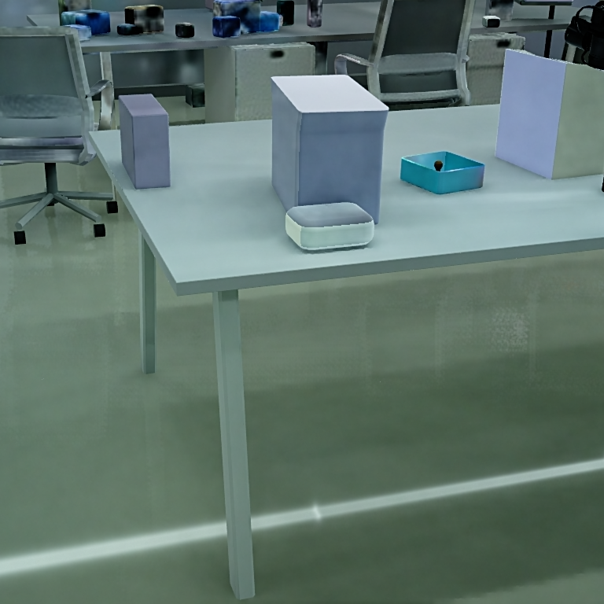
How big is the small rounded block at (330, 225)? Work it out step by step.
Physical size ≈ 16.1 cm
Opposite edges: (286, 229), (373, 222)
Size in the image = √((373 - 286)² + (229 - 222)²) = 87 px
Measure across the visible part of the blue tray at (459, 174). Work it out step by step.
Physical size ≈ 18.5 cm
Opposite edges: (400, 172), (484, 172)
Size in the image = 484 - 400 = 84 px
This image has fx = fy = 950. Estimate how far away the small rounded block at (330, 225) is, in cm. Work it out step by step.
Distance from the camera = focal length × physical size / size in the image = 950 × 16.1 / 87 = 175.8 cm
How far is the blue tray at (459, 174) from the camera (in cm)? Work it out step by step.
Distance from the camera = focal length × physical size / size in the image = 950 × 18.5 / 84 = 209.2 cm
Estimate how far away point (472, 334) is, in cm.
311.7
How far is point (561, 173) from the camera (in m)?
2.152
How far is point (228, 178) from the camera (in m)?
2.177
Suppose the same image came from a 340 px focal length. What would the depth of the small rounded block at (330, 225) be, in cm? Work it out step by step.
Distance from the camera = focal length × physical size / size in the image = 340 × 16.1 / 87 = 62.9 cm
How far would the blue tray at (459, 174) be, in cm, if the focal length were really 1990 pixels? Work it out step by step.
Distance from the camera = focal length × physical size / size in the image = 1990 × 18.5 / 84 = 438.3 cm
